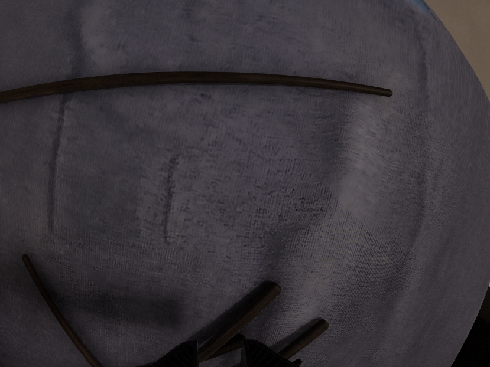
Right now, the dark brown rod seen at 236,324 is 3cm from the gripper tips.
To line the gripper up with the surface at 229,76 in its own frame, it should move 1cm to the right and 13cm up.
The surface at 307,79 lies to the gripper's right.
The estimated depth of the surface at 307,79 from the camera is 12cm.
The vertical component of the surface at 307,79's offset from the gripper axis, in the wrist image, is 13cm up.
